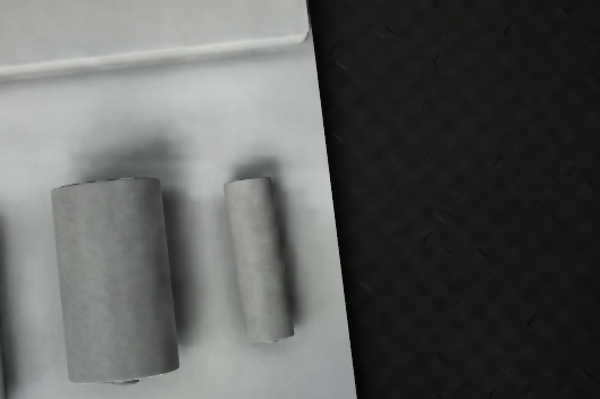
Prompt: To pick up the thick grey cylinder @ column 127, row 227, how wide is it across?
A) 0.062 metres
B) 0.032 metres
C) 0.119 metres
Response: B) 0.032 metres

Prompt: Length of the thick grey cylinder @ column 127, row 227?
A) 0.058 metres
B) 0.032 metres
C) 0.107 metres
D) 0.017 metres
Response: A) 0.058 metres

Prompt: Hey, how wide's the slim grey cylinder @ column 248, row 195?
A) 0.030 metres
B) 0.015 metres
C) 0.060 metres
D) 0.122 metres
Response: B) 0.015 metres

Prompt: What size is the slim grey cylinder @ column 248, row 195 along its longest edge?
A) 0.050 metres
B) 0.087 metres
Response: A) 0.050 metres

